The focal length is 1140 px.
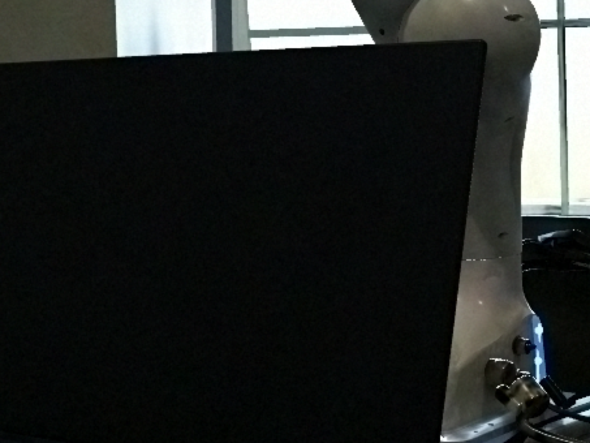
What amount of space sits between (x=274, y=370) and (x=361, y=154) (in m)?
0.134

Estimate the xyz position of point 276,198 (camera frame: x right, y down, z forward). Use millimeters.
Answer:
(-11, -14, 683)

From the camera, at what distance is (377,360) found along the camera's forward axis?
623 mm

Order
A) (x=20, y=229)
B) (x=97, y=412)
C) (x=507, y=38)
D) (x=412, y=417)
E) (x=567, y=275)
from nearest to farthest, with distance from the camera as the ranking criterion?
(x=412, y=417)
(x=97, y=412)
(x=20, y=229)
(x=507, y=38)
(x=567, y=275)

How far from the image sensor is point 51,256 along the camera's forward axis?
771 mm

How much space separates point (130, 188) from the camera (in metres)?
0.746

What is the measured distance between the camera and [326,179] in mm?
667

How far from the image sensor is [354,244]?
0.647 m

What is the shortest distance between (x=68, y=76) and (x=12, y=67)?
2.29 inches

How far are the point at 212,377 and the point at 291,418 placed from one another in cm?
6.1

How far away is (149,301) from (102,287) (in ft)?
0.135

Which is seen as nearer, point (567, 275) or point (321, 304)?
point (321, 304)

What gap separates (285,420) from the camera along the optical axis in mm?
646

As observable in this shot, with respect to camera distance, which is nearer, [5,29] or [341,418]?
[341,418]

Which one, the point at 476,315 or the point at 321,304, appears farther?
the point at 476,315

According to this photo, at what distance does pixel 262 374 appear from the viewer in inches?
26.02

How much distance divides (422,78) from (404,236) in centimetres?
9.2

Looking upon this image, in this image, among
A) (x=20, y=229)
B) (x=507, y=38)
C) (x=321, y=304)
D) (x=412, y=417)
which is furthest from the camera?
(x=507, y=38)

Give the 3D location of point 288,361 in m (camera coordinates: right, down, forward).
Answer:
(-0.004, 0.080, 0.653)

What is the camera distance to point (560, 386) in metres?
1.620

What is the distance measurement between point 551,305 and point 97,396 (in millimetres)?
1068

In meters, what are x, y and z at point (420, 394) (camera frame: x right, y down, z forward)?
(0.067, 0.092, 0.605)

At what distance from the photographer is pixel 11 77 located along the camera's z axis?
832mm
